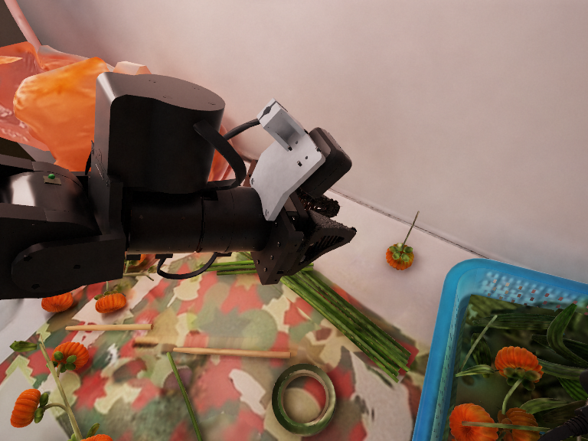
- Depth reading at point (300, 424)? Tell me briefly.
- The camera is 313 mm from point (300, 424).
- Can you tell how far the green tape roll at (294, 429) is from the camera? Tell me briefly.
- It's about 311 mm away.
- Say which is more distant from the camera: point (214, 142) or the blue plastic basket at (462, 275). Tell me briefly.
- I'd go with the blue plastic basket at (462, 275).
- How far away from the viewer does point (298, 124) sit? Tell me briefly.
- Depth: 255 mm.
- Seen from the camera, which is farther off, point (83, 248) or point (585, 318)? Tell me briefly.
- Point (585, 318) is deeper.
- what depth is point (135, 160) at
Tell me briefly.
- That's 202 mm.
